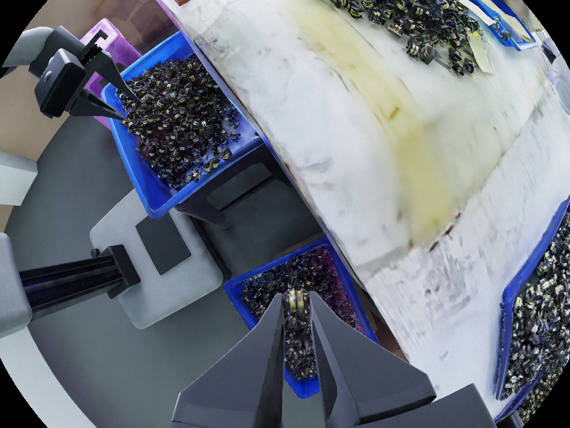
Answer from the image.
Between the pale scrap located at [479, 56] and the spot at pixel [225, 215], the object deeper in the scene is the spot at pixel [225, 215].
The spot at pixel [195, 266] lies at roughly 26 in from the camera.
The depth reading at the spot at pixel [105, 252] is 23 in.
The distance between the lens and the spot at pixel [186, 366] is 33 in.
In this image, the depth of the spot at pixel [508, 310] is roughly 5 in.
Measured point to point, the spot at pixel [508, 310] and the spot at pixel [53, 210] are 75 in apart.
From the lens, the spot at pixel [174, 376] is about 33 in away.
